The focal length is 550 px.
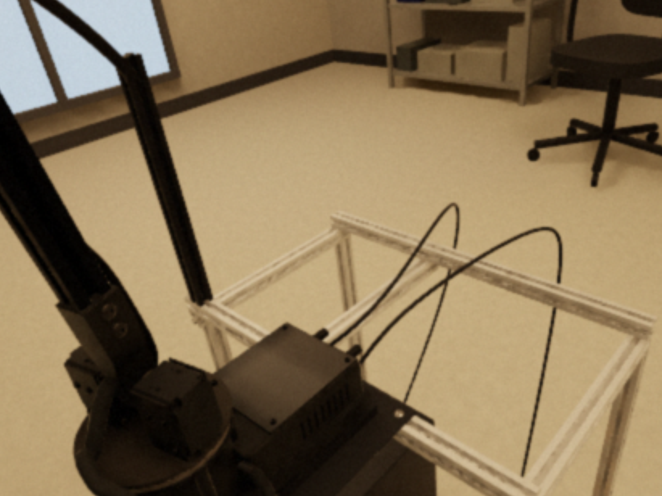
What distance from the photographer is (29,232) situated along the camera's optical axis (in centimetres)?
26.5

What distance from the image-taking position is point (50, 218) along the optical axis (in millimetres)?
276

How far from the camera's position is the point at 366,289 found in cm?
179.4

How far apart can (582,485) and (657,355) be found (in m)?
0.486

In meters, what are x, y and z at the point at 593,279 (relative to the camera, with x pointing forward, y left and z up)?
(1.683, -0.830, -0.101)

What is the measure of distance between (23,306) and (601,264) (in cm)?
196.1

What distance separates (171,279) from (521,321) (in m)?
1.207

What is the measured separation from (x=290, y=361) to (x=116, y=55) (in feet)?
1.025

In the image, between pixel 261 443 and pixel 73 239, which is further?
pixel 261 443

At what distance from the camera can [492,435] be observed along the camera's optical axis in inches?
48.14

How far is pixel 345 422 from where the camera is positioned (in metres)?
0.437

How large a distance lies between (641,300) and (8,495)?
172.2cm

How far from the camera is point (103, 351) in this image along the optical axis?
1.003 feet

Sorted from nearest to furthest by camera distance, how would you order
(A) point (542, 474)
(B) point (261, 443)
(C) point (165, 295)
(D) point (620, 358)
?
(B) point (261, 443) → (A) point (542, 474) → (D) point (620, 358) → (C) point (165, 295)

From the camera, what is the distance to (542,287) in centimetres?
60.3

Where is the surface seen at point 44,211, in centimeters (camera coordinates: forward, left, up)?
(27.3, 13.6, 1.7)

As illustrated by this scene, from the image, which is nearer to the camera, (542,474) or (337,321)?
(542,474)

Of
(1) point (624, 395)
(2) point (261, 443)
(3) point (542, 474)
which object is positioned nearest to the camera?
(2) point (261, 443)

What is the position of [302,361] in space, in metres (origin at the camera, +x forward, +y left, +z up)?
(0.441, 0.023, -0.092)

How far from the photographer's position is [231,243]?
217.5cm

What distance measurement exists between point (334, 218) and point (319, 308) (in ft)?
3.111

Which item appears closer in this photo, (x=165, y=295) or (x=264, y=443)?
(x=264, y=443)

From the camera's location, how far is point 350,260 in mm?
856
